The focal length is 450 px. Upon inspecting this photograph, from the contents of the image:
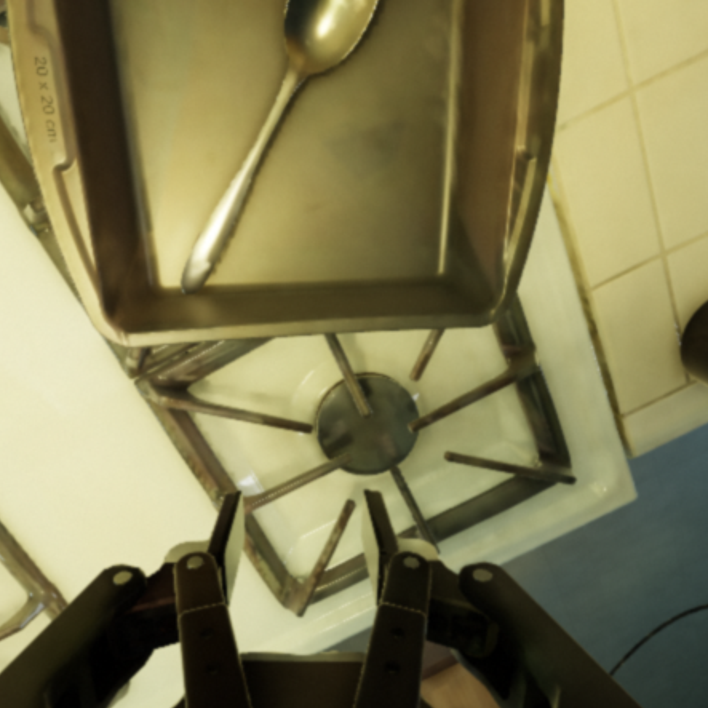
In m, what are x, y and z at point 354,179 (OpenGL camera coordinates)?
(-0.002, 0.098, -0.264)

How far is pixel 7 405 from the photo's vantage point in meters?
0.277

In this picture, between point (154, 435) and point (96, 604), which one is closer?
point (96, 604)

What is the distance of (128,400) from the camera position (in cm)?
29.4

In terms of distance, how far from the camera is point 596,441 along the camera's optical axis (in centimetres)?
38.0

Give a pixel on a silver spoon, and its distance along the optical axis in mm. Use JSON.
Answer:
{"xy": [322, 3], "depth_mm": 234}

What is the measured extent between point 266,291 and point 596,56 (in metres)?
0.251

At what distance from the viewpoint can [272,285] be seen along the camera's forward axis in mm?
268

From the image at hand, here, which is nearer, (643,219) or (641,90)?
(641,90)

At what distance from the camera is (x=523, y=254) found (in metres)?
0.247

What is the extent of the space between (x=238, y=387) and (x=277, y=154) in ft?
0.547

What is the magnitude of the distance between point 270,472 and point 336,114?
256 mm

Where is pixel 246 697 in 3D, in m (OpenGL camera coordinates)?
(-0.021, -0.066, -0.082)

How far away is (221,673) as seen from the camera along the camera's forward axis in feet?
0.280

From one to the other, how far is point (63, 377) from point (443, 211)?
0.265 meters

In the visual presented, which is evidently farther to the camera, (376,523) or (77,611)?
(376,523)

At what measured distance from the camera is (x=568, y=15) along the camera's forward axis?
11.75 inches

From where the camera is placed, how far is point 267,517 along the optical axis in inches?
13.93
